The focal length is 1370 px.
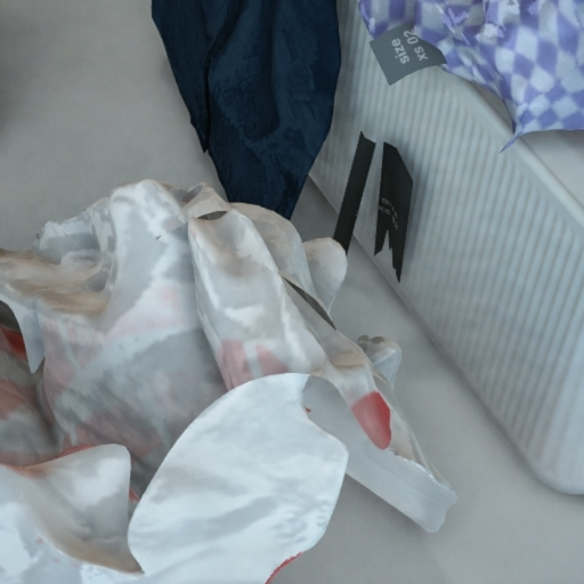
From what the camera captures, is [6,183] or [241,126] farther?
[6,183]

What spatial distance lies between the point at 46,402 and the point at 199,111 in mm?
225

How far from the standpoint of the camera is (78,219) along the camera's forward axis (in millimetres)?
634

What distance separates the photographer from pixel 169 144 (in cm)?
81.0

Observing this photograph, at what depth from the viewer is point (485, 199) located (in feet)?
2.05

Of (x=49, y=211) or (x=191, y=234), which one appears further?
(x=49, y=211)

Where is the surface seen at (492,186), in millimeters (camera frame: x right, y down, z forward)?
(90, -47, 615)

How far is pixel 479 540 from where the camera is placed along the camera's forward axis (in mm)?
647

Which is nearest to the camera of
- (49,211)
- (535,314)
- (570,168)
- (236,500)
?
(236,500)

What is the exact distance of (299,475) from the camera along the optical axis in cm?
49.2

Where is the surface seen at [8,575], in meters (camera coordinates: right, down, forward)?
(-0.097, 0.097, 0.470)

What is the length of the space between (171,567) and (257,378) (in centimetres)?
8.0

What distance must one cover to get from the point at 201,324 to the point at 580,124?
0.598 feet

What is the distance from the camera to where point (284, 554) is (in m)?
0.49

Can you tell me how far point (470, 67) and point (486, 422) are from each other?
0.625 ft

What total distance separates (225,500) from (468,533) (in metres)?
0.20

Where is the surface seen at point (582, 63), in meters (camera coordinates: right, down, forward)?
(0.120, -0.095, 0.567)

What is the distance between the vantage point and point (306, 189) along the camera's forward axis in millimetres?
789

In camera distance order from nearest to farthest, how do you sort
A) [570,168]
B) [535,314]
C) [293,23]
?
[570,168]
[535,314]
[293,23]

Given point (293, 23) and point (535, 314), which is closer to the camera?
point (535, 314)

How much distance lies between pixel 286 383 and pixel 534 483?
0.22m

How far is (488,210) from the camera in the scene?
625mm

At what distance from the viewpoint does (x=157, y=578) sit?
1.538 ft
